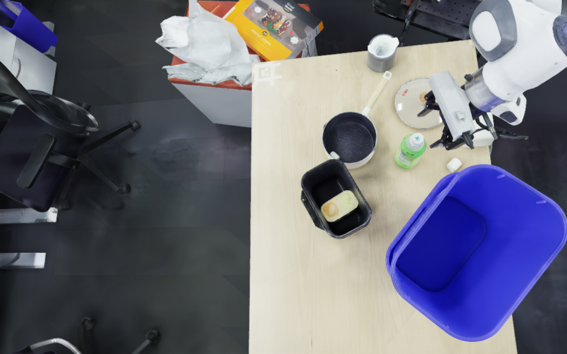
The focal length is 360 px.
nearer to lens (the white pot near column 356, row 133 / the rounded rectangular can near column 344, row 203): the rounded rectangular can
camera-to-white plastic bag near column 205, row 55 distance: 131 cm
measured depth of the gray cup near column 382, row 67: 115 cm
